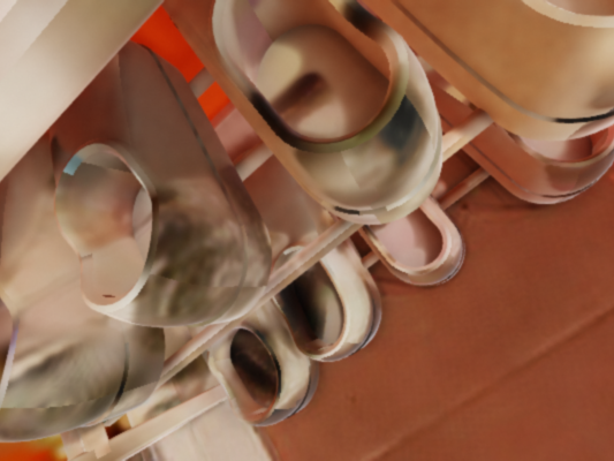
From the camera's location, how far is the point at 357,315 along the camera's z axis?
0.272 m

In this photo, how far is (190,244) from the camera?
13.7 cm

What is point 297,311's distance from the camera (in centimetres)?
30.9

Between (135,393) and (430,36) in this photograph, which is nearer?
(430,36)

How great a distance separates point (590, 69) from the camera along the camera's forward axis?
0.099m

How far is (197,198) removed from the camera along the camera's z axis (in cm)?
15.3

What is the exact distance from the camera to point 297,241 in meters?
0.290

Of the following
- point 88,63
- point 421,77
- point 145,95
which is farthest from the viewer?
point 145,95

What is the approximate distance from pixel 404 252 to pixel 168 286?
9.13 inches

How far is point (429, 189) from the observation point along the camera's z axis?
14.6 centimetres

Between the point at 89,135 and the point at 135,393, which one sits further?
the point at 135,393

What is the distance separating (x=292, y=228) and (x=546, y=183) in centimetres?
21.6

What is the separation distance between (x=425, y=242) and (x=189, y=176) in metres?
0.228

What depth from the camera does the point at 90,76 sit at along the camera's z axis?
0.150 ft

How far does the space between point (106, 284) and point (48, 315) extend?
4.1cm

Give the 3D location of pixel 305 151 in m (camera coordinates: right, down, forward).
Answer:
(0.000, -0.028, 0.109)

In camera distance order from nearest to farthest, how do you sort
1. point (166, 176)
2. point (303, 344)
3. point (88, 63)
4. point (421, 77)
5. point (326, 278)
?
1. point (88, 63)
2. point (421, 77)
3. point (166, 176)
4. point (303, 344)
5. point (326, 278)

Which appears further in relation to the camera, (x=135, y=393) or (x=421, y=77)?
(x=135, y=393)

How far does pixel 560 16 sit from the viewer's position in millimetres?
95

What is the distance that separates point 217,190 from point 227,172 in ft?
0.083

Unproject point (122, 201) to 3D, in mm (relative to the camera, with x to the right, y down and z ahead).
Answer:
(-107, -17, 189)

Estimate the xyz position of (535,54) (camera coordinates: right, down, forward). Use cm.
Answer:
(8.4, -6.5, 10.8)

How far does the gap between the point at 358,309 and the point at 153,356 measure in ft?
0.531
